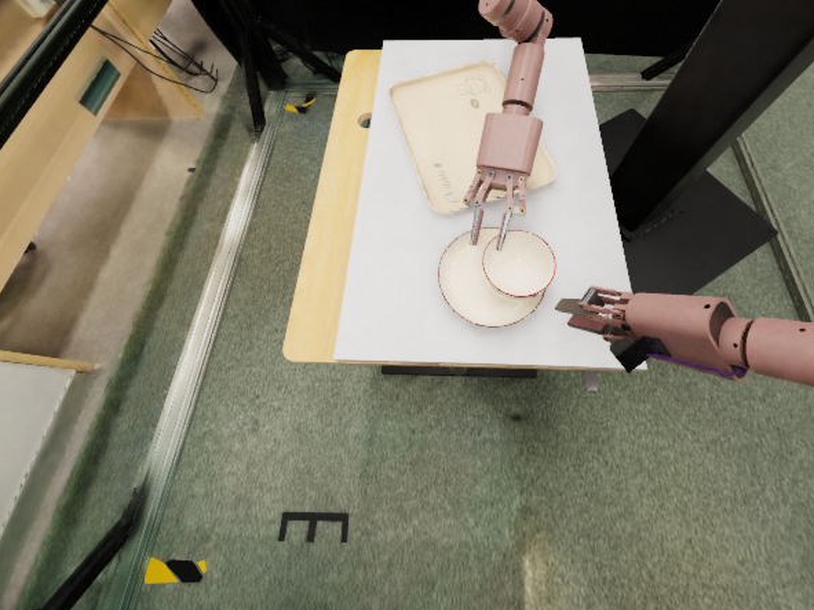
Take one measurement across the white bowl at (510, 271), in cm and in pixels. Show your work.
Real span ≈ 11.9 cm
Edges: (484, 278), (553, 252)
Span in pixels = √((553 - 484)² + (278 - 252)²) = 74 px
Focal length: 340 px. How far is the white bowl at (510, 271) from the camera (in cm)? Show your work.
Depth = focal length · real span / span in pixels = 340 · 11.9 / 74 = 54.7 cm
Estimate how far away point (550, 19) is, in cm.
50.6
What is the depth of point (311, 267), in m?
0.65
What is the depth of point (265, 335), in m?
1.21
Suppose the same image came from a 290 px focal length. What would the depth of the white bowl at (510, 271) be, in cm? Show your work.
Depth = focal length · real span / span in pixels = 290 · 11.9 / 74 = 46.6 cm
